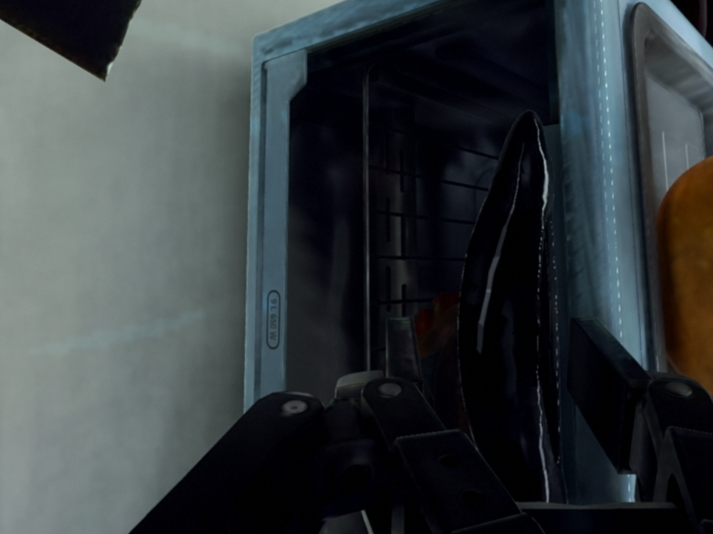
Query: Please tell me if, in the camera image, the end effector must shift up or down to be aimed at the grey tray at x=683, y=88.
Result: up
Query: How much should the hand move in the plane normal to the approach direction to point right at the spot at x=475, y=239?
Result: 0.2 cm left / 2.7 cm up
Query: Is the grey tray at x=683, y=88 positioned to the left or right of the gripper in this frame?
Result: right
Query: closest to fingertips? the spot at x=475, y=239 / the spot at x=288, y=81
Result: the spot at x=475, y=239
